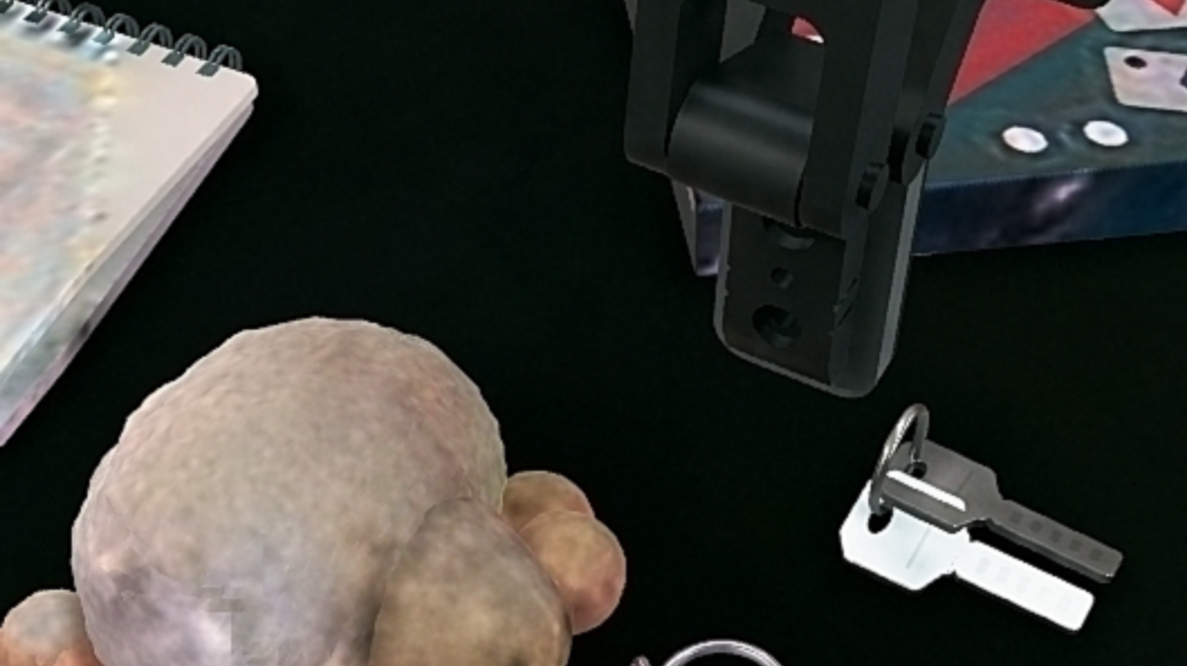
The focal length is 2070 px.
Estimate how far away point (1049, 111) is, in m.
0.39
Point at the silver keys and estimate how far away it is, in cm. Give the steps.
Location: (916, 539)
Endpoints: (873, 477), (1088, 612)
Size in pixels = √((1088 − 873)² + (612 − 477)²) = 254 px
Physical size ≈ 4.1 cm
Distance = focal length × physical size ÷ size in pixels = 2070 × 4.1 ÷ 254 = 33.4 cm
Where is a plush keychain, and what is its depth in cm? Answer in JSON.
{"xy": [369, 458], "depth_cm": 28.9}
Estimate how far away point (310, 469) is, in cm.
28.4
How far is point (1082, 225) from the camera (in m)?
0.39
